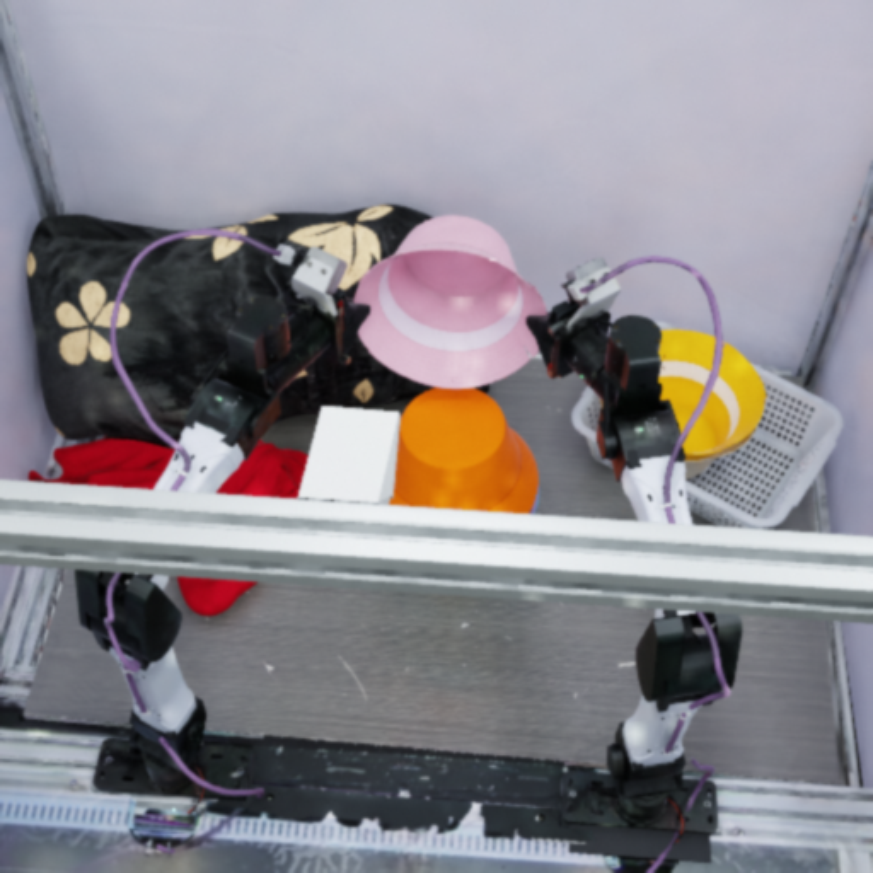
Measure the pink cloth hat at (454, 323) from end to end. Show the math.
Actual size ≈ 21.9 cm
Edges: (401, 243), (493, 381)
Apparent size = √((493 - 401)² + (381 - 243)²) = 166 px
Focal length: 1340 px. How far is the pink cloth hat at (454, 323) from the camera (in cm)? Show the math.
Distance = focal length × actual size / apparent size = 1340 × 21.9 / 166 = 176.8 cm
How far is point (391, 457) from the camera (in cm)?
85.4
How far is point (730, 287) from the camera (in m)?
2.10
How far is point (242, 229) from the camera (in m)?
2.01
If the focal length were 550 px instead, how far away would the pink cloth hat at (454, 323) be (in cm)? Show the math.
Distance = focal length × actual size / apparent size = 550 × 21.9 / 166 = 72.6 cm
